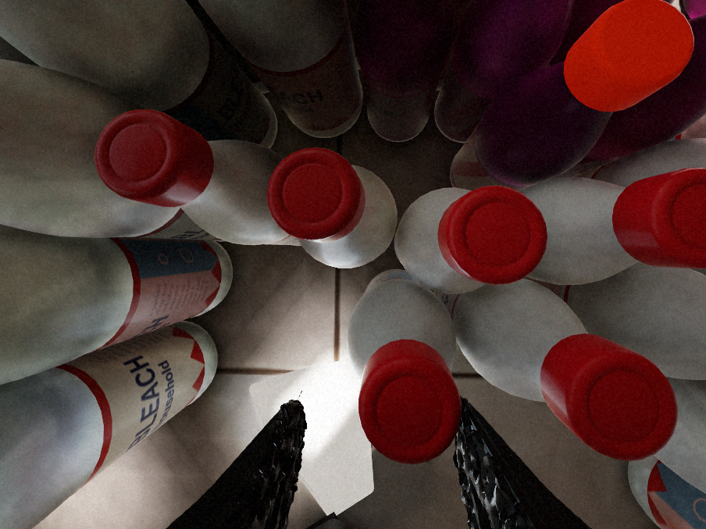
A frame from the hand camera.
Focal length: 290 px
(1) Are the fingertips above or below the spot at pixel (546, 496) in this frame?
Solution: above
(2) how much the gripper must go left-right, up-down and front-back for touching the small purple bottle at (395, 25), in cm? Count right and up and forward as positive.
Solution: +0.8, +13.0, +8.3
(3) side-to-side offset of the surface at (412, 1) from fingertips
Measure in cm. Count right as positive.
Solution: +1.5
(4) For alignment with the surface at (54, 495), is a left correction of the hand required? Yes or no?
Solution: yes
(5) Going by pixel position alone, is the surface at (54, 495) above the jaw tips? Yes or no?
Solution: no
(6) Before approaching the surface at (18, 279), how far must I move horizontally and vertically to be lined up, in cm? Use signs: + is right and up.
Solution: -13.4, +3.1
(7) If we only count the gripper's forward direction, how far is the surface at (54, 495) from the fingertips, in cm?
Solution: 1.6
